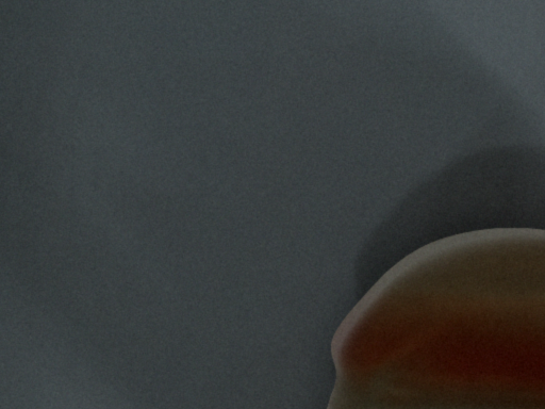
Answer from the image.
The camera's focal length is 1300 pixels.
> I need to know which is nearer the camera, the surface at x=288, y=364 or the surface at x=438, y=379. Answer in JSON.
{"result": "surface at x=438, y=379"}
> Work out how far the surface at x=200, y=334 is from the surface at x=452, y=315. Report lengths in centimetres. Answer in JSON.
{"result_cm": 7}
> Which is the more distant of the surface at x=1, y=322 and the surface at x=452, y=315? Answer in JSON.
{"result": "surface at x=1, y=322"}
> Depth of the surface at x=200, y=334 from the viewer (centimetres)? Answer in JSON.
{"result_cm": 23}
> Let me know the depth of the surface at x=202, y=274. Report lengths in centimetres. Answer in JSON.
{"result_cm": 23}
> distance the surface at x=438, y=379 and the surface at x=288, y=364
Report lengths in centimetres. Answer in JSON.
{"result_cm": 6}
> What's the distance to the surface at x=468, y=187 from the camera position (centimetres)? Answer in JSON.
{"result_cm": 23}
